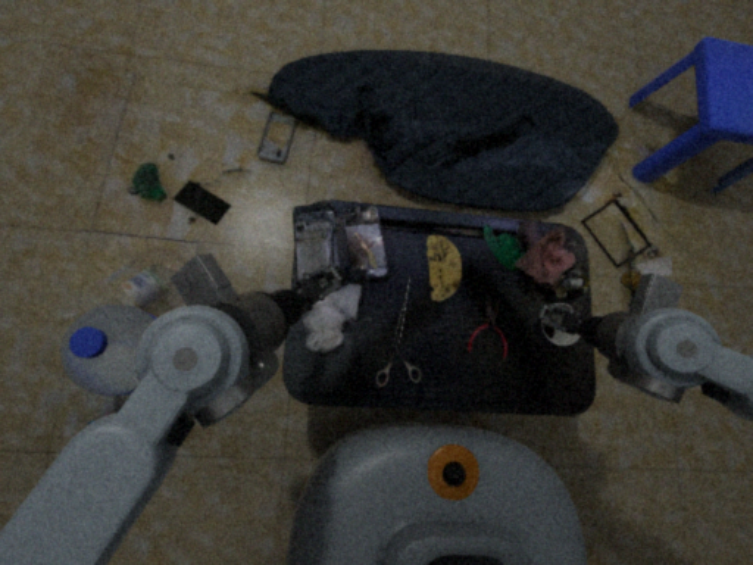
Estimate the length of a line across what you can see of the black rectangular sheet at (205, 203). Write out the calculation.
Actual span ~ 12.1 cm
Edge pixels: (182, 189), (223, 215)
Span in the image = sqrt((223 - 182)**2 + (215 - 189)**2) = 49 px
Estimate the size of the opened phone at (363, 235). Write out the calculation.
Actual span ~ 15.1 cm
Edge pixels: (359, 206), (371, 279)
Span in the image = sqrt((371 - 359)**2 + (279 - 206)**2) = 74 px
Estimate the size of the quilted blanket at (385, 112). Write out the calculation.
Actual span ~ 94.7 cm
Edge pixels: (269, 87), (601, 161)
Span in the image = sqrt((601 - 269)**2 + (161 - 87)**2) = 340 px
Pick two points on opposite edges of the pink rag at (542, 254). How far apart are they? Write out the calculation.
Actual span ~ 10.4 cm
Edge pixels: (525, 253), (574, 258)
Span in the image = sqrt((574 - 525)**2 + (258 - 253)**2) = 49 px
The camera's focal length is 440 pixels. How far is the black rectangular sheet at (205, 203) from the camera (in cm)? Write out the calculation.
Distance from the camera = focal length * actual span / span in the image = 440 * 12.1 / 49 = 108.7 cm
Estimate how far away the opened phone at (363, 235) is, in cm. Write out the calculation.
Distance from the camera = focal length * actual span / span in the image = 440 * 15.1 / 74 = 89.8 cm
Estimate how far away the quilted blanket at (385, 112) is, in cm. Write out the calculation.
Distance from the camera = focal length * actual span / span in the image = 440 * 94.7 / 340 = 122.6 cm
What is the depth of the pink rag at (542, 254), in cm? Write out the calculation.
Distance from the camera = focal length * actual span / span in the image = 440 * 10.4 / 49 = 93.4 cm
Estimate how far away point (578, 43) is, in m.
1.38
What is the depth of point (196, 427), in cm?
99.7
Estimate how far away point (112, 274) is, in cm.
104.3
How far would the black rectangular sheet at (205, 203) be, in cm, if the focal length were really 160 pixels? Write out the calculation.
Distance from the camera = focal length * actual span / span in the image = 160 * 12.1 / 49 = 39.5 cm
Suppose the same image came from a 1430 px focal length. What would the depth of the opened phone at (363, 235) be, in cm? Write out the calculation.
Distance from the camera = focal length * actual span / span in the image = 1430 * 15.1 / 74 = 291.8 cm
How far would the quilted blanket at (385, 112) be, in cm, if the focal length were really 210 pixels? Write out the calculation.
Distance from the camera = focal length * actual span / span in the image = 210 * 94.7 / 340 = 58.5 cm
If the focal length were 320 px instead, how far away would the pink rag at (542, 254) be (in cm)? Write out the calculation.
Distance from the camera = focal length * actual span / span in the image = 320 * 10.4 / 49 = 67.9 cm
